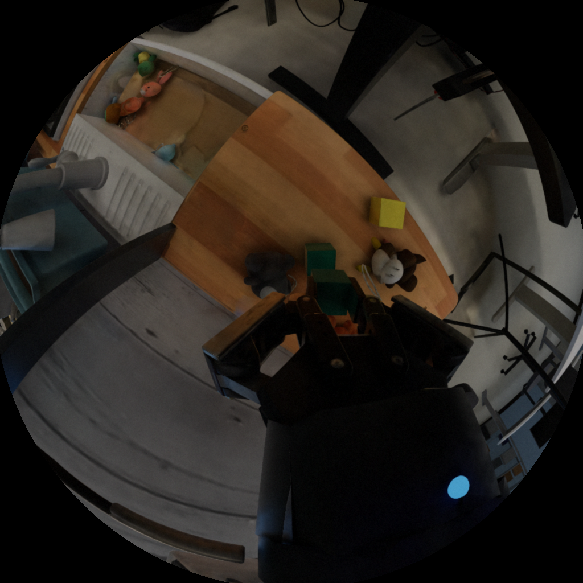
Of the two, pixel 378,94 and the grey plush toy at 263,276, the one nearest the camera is the grey plush toy at 263,276.
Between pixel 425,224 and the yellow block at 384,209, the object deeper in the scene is pixel 425,224.
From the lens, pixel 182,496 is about 74 mm away.
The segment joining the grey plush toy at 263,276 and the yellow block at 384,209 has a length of 141 mm.
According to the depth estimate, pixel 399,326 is 117 mm from the camera.
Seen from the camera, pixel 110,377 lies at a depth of 99 mm.
